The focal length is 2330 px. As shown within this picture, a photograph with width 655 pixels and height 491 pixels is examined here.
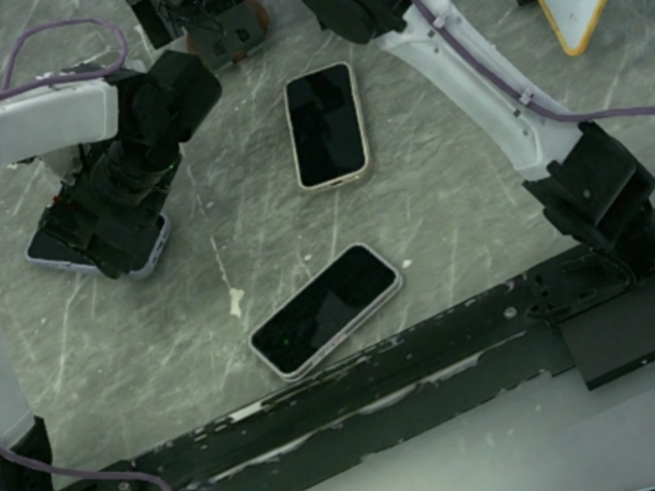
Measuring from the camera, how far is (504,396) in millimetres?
2115

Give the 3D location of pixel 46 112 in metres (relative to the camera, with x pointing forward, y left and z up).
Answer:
(2.036, 0.246, 0.117)

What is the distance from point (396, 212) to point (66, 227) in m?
0.322

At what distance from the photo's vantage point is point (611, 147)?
204.0 cm

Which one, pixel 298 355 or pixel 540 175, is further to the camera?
pixel 298 355

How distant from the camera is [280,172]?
236.8cm

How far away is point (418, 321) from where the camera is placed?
2.199m

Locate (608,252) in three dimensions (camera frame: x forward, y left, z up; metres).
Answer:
(2.056, -0.248, -0.006)

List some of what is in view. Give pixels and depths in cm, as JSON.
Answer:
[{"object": "black phone", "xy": [278, 346], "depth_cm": 222.5}]

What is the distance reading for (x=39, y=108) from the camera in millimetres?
2028

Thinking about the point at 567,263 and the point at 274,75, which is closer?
the point at 567,263

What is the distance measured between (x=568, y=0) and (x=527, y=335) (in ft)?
1.177

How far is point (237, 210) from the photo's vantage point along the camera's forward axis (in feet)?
7.741

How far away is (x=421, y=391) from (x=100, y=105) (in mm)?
395

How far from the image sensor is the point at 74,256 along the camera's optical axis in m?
2.386

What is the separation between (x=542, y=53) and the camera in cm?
233.3

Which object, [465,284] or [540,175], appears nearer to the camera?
[540,175]

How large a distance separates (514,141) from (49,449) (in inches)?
20.00
